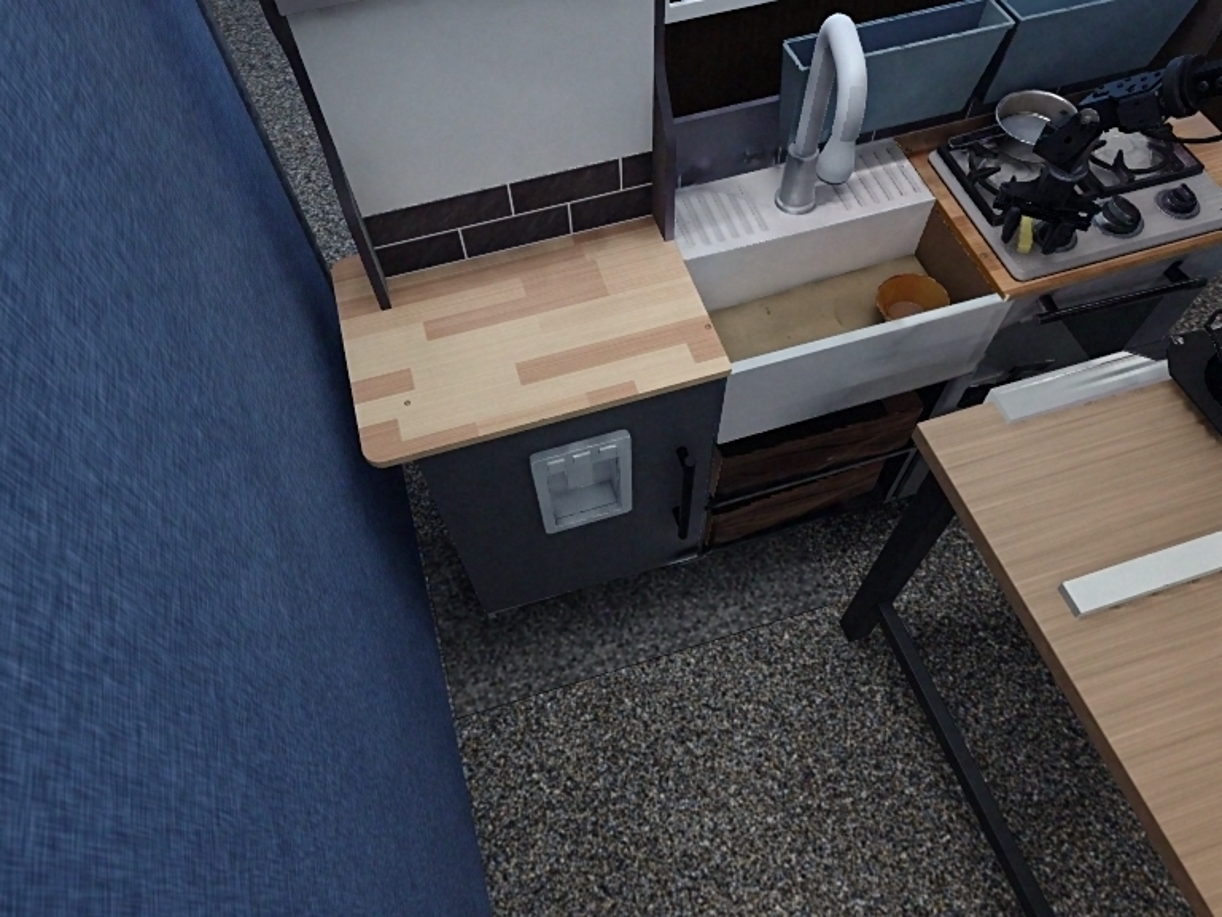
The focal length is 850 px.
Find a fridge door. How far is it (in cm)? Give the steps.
Location: (565, 515)
Endpoints: (450, 536), (709, 467)
Size in pixels = √((709 − 450)² + (536 − 467)²) = 268 px
Actual size ≈ 33.7 cm
Depth = focal length × actual size / size in pixels = 850 × 33.7 / 268 = 106.9 cm
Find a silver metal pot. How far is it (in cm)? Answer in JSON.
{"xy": [1019, 113], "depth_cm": 103.6}
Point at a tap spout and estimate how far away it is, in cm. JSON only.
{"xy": [852, 101], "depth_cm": 77.2}
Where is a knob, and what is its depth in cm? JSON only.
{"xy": [1127, 215], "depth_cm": 94.6}
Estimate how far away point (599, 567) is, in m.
1.251
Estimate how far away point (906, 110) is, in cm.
99.0
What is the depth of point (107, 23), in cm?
53.7
